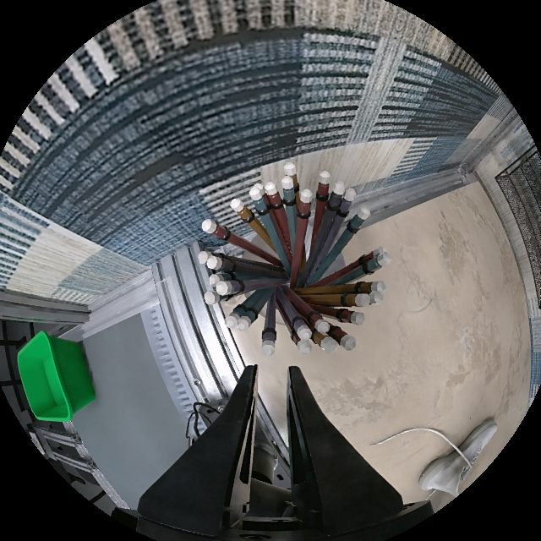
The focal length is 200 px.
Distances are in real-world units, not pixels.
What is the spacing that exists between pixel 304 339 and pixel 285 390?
0.190 metres

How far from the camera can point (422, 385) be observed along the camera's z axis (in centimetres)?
22.1

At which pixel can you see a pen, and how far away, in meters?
(268, 334), 0.102 meters

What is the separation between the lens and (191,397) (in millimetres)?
239

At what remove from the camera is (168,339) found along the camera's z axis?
0.848 ft

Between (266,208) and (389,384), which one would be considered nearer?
(266,208)

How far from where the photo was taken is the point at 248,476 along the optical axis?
0.181 ft

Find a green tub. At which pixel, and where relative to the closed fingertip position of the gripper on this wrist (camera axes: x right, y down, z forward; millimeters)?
(74, 385), offset (-349, 152, 101)

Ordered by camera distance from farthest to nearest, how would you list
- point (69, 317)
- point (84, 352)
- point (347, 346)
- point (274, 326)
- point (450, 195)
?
point (450, 195)
point (84, 352)
point (69, 317)
point (274, 326)
point (347, 346)

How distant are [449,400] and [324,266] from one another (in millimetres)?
370

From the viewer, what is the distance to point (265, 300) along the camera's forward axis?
0.140m

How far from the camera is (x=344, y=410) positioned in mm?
226

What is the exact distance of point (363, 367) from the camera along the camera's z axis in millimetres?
238

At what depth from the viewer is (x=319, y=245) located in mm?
146

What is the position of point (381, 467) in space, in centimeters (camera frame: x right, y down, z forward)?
(19.2, 34.0, 19.1)

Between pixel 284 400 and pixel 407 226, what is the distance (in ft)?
1.076

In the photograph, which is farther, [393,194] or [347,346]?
[393,194]

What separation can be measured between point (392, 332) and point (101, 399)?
530 millimetres

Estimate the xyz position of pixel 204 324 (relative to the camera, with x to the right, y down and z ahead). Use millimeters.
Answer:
(-91, 74, 263)
